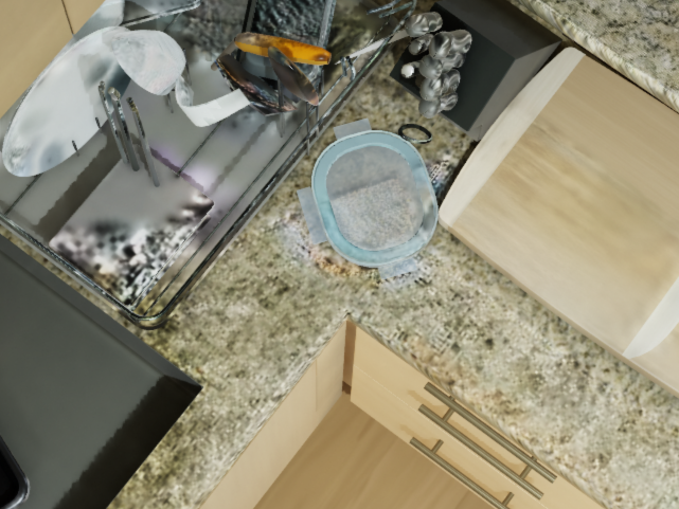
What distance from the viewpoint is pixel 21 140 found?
7.597 feet

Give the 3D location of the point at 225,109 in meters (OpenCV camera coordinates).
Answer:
(-0.144, -0.183, 2.280)

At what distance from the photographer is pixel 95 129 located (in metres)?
2.440

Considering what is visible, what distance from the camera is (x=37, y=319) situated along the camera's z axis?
2.535m

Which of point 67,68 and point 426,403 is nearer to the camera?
point 67,68

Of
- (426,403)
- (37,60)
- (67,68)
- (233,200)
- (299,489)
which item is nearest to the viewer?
(37,60)

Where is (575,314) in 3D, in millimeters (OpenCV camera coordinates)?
(312, 80, 2378)

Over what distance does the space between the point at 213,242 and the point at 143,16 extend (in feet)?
1.030

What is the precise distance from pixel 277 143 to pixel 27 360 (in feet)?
1.509

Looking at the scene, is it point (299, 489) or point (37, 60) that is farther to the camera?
point (299, 489)

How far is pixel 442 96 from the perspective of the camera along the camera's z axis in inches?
87.78

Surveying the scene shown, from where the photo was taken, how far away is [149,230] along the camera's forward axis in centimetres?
236.2

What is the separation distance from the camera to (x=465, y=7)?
2.357 meters

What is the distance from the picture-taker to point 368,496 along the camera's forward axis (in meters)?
3.174

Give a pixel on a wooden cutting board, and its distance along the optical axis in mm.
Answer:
(656, 206), 2422 mm

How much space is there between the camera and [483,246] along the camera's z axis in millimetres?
2403

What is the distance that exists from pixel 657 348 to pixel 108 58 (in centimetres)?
81.2

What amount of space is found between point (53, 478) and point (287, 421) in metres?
0.429
